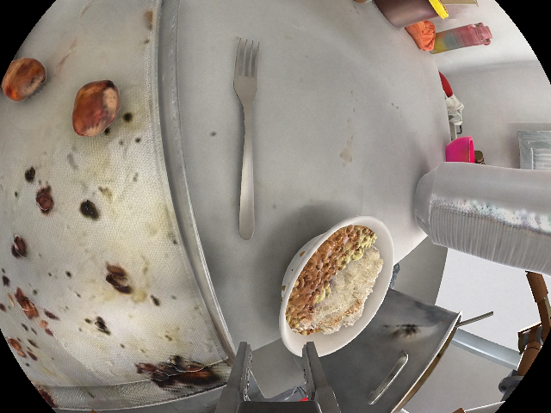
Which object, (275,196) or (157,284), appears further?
(275,196)

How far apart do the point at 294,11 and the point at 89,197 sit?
12.01 inches

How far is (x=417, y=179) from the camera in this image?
352mm

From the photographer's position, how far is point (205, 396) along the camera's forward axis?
0.922 m

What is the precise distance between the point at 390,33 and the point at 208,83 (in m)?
0.422

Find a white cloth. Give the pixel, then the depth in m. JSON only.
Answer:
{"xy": [451, 101], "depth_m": 0.654}

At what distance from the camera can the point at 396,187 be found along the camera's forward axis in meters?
0.311

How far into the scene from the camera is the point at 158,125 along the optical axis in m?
0.140

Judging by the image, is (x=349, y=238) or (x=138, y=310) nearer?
(x=138, y=310)

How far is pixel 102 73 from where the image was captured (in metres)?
0.105

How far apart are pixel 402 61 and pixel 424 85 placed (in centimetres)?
11.4

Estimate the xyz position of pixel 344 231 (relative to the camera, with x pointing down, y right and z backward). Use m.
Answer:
(0.026, 0.071, -0.203)

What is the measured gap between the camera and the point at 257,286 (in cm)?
20.7

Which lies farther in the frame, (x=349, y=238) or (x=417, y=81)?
(x=417, y=81)

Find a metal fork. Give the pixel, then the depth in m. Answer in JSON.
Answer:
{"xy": [240, 85], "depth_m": 0.169}

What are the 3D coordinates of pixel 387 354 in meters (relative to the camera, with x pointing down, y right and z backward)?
(0.252, 0.191, -0.253)

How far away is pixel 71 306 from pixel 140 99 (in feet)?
0.656

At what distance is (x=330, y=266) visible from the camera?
0.210 metres

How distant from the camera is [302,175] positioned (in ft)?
0.709
